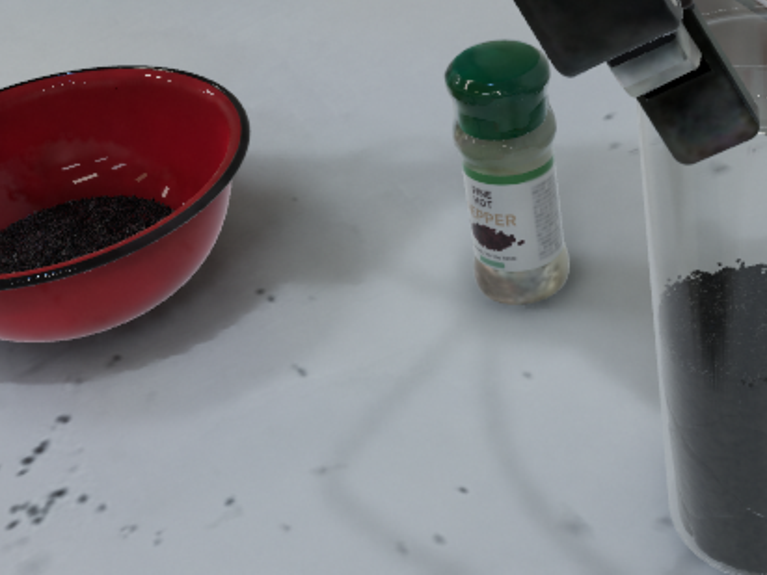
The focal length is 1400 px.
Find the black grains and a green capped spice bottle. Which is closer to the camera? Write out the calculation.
Black grains: pixel (80, 240), depth ≈ 59.7 cm
Green capped spice bottle: pixel (514, 226), depth ≈ 53.2 cm
Comparison: 53.2 < 59.7
Closer: green capped spice bottle
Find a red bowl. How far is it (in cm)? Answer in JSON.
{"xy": [75, 125], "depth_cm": 62.5}
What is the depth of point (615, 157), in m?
0.64
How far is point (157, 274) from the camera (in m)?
0.54
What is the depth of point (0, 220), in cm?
60.9
